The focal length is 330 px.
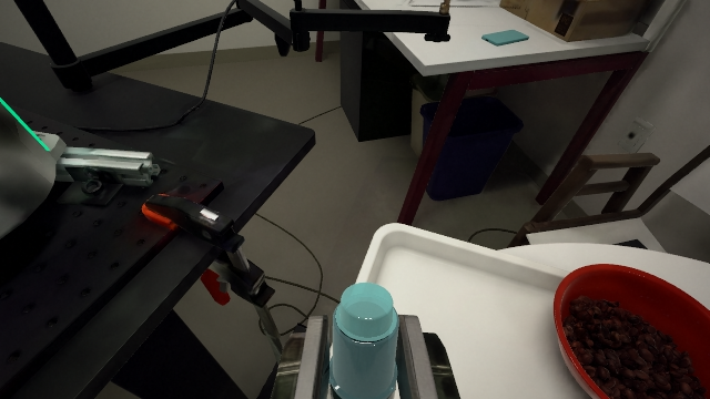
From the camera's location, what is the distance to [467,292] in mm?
387

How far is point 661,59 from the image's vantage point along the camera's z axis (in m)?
1.019

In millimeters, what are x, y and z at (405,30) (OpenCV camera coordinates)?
(72, -240, 463)

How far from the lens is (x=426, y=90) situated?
1.625 metres

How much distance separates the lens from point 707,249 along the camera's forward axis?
0.994 meters

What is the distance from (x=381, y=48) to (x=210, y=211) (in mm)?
1396

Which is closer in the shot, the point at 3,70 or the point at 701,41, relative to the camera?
the point at 3,70

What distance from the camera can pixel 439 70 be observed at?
83.9cm

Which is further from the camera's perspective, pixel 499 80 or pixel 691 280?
pixel 499 80

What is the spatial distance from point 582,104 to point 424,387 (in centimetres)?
156.6

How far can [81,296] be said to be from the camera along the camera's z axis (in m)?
0.245

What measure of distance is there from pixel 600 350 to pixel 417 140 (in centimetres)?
142.3

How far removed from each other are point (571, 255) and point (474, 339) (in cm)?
19.7

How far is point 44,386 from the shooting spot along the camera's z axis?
0.213m

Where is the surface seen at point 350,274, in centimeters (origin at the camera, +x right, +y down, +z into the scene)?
(-1.9, 28.3, 123.2)

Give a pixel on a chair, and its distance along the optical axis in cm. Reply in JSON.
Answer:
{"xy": [691, 186], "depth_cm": 86.9}

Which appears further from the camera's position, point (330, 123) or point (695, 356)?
point (330, 123)

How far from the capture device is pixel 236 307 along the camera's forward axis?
1130 millimetres
